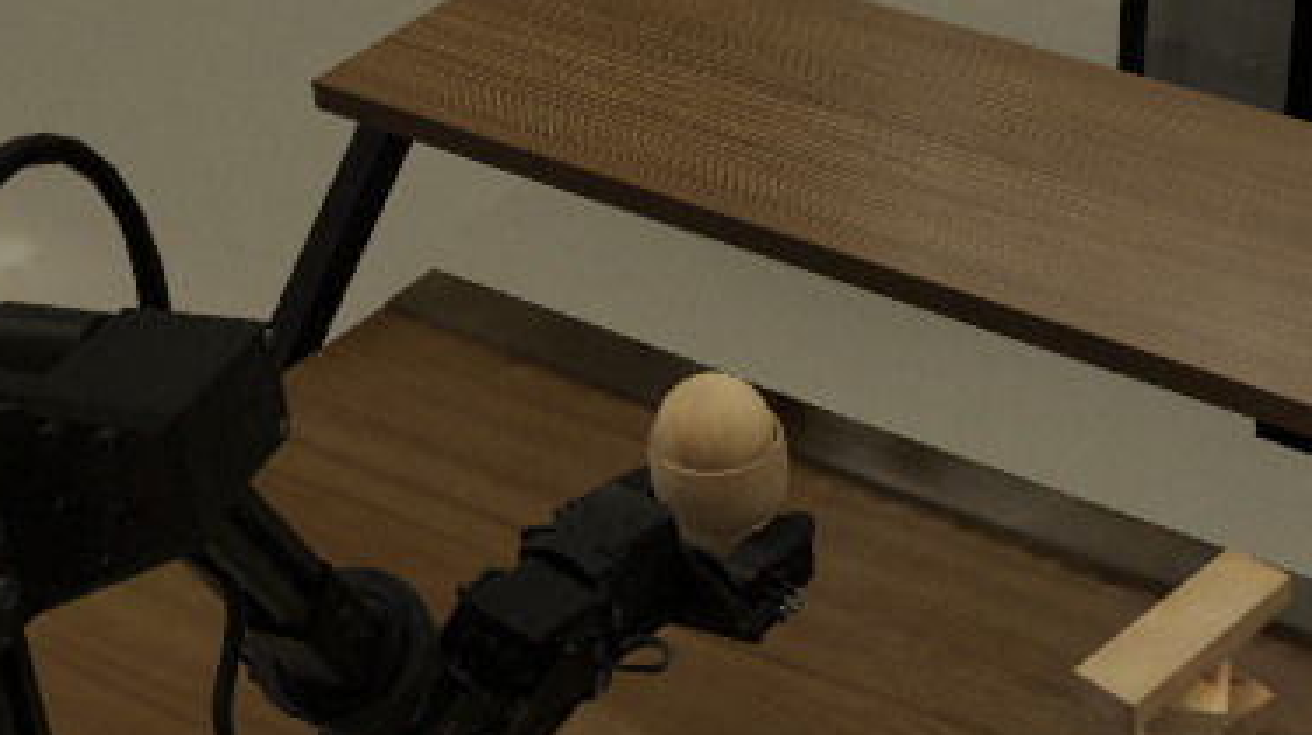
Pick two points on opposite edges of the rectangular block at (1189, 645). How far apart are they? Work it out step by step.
Real span ≈ 3.2 cm
Edge pixels: (1156, 605), (1210, 670)
Apparent span = √((1210 − 1156)² + (670 − 605)²) = 85 px
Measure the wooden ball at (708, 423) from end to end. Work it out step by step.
Real span ≈ 4.1 cm
Edge pixels: (654, 423), (772, 423)
Apparent span = 772 − 654 = 118 px
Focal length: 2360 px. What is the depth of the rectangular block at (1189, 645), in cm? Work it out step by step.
Distance from the camera = focal length × real span ÷ apparent span = 2360 × 3.2 ÷ 85 = 88.8 cm
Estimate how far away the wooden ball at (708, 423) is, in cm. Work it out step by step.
Distance from the camera = focal length × real span ÷ apparent span = 2360 × 4.1 ÷ 118 = 82.0 cm
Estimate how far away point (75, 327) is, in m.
0.500
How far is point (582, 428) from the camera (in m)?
1.116
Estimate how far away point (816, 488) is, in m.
1.080
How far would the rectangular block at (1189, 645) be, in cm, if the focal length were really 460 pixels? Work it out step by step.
Distance from the camera = focal length × real span ÷ apparent span = 460 × 3.2 ÷ 85 = 17.3 cm
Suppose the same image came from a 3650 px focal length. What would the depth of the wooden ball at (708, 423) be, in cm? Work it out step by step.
Distance from the camera = focal length × real span ÷ apparent span = 3650 × 4.1 ÷ 118 = 126.8 cm
